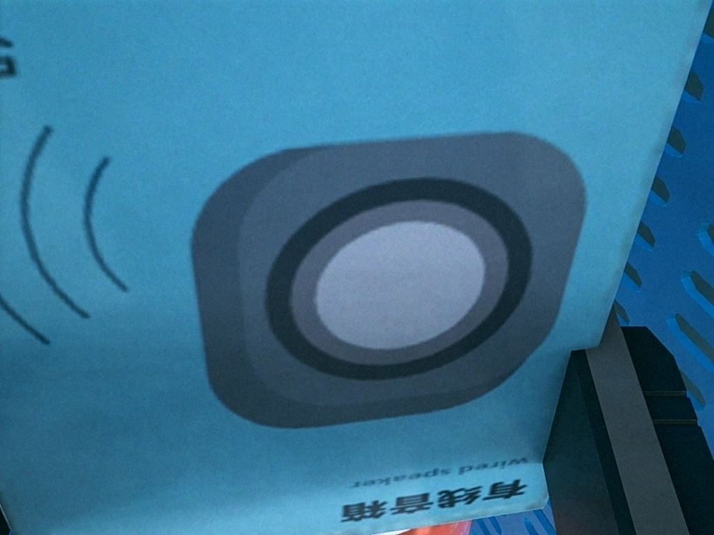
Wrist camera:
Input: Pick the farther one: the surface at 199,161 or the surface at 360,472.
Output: The surface at 360,472
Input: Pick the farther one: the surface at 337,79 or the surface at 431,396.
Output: The surface at 431,396
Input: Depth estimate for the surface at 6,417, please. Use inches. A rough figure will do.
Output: Approx. 3 inches
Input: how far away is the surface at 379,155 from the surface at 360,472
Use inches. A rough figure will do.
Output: Approx. 2 inches
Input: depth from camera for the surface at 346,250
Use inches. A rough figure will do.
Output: Approx. 3 inches
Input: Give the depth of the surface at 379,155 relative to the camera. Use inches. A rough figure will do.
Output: Approx. 3 inches
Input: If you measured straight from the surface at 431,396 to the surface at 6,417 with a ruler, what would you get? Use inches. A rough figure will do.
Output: Approx. 2 inches
